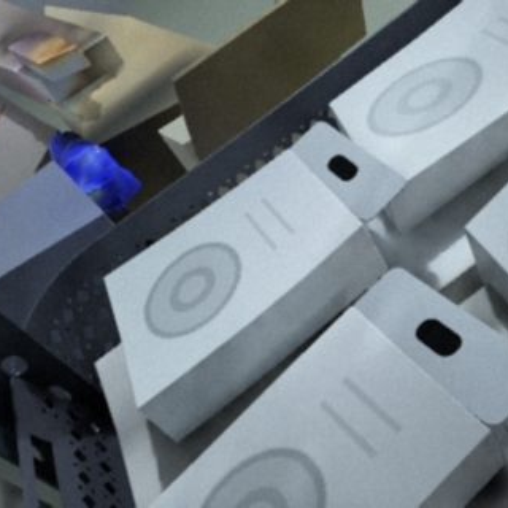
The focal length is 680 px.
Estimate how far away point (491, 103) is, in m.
0.28
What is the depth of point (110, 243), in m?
0.35
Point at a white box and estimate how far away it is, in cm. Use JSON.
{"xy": [264, 235], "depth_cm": 28.7}
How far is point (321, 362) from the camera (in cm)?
23.6
